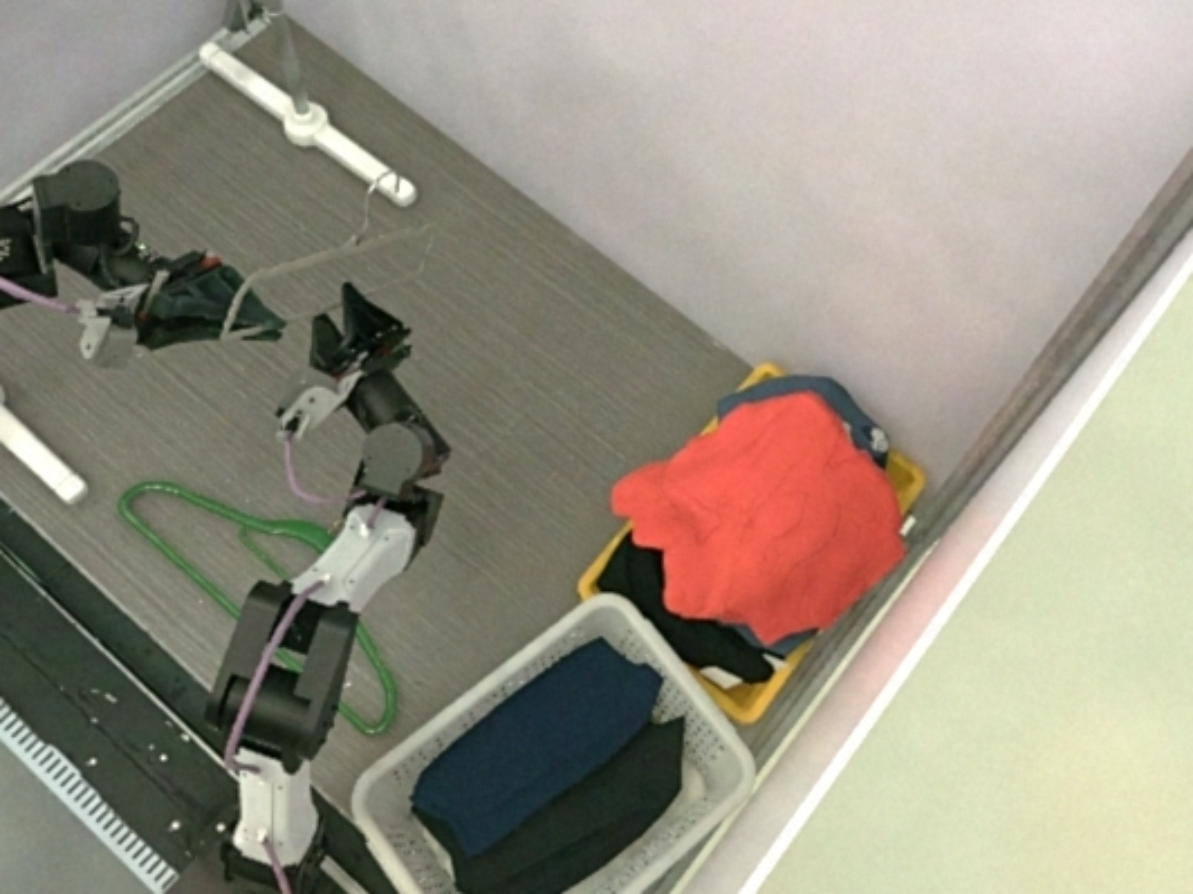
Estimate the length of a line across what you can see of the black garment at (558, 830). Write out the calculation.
Physical size ≈ 24.6 cm
Edge pixels: (453, 869), (681, 787)
Size in pixels = √((681 − 453)² + (869 − 787)²) = 242 px
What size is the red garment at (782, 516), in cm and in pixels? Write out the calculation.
Physical size ≈ 27.5 cm
Edge pixels: (663, 591), (872, 461)
Size in pixels = √((872 − 663)² + (591 − 461)²) = 246 px
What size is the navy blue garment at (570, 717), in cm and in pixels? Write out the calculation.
Physical size ≈ 26.7 cm
Edge pixels: (437, 818), (647, 660)
Size in pixels = √((647 − 437)² + (818 − 660)²) = 263 px
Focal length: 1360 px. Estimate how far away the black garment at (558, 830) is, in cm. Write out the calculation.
Distance = focal length × physical size / size in pixels = 1360 × 24.6 / 242 = 138.2 cm
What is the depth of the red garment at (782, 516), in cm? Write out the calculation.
Distance = focal length × physical size / size in pixels = 1360 × 27.5 / 246 = 152.0 cm
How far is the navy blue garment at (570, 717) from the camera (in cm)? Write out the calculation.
Distance = focal length × physical size / size in pixels = 1360 × 26.7 / 263 = 138.1 cm
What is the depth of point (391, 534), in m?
1.274
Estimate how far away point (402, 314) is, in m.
1.731
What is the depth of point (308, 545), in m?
1.575
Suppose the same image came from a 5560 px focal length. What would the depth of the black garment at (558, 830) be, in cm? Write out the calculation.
Distance = focal length × physical size / size in pixels = 5560 × 24.6 / 242 = 565.2 cm
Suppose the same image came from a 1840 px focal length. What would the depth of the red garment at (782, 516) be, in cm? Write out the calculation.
Distance = focal length × physical size / size in pixels = 1840 × 27.5 / 246 = 205.7 cm
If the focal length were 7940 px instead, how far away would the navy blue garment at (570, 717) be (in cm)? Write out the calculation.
Distance = focal length × physical size / size in pixels = 7940 × 26.7 / 263 = 806.1 cm
